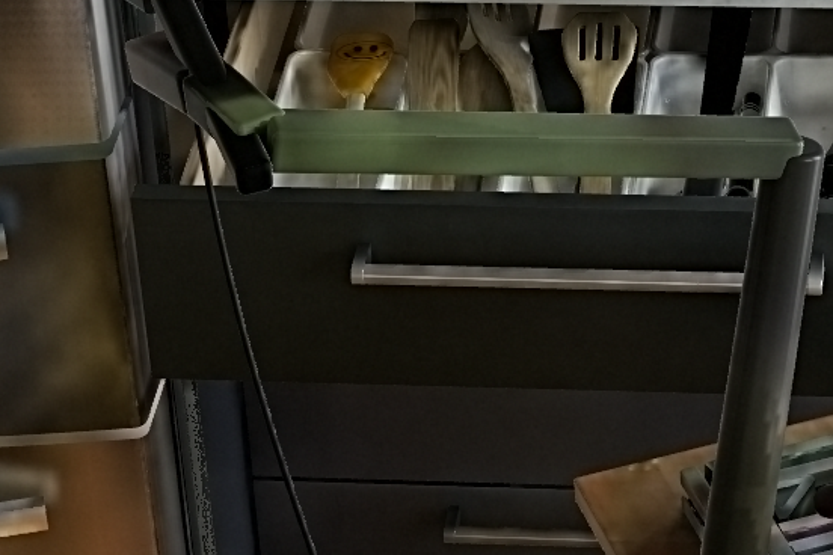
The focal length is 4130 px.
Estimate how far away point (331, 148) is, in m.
2.20
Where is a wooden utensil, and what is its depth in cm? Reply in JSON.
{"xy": [599, 91], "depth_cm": 313.2}
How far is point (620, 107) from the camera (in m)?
3.18
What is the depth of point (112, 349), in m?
3.08
